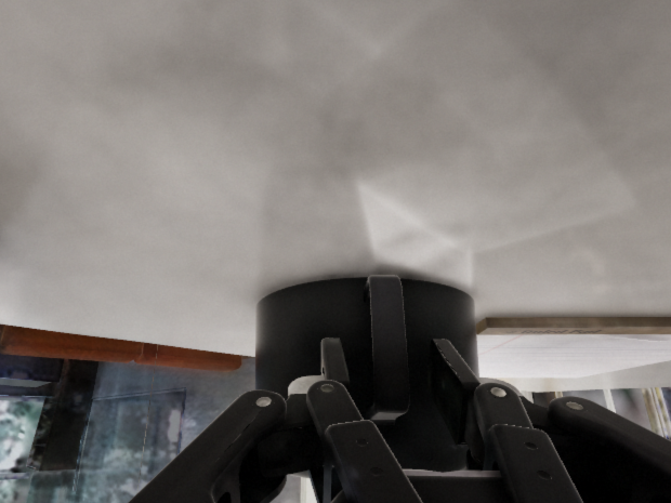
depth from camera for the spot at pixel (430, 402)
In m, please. 0.182 metres
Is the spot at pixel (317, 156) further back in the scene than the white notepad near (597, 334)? no
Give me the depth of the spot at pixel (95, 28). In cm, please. 7.2 centimetres
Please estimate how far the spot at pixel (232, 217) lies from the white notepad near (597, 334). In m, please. 0.271 metres
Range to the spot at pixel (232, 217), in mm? 140 millimetres
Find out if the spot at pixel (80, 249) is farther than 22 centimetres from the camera no
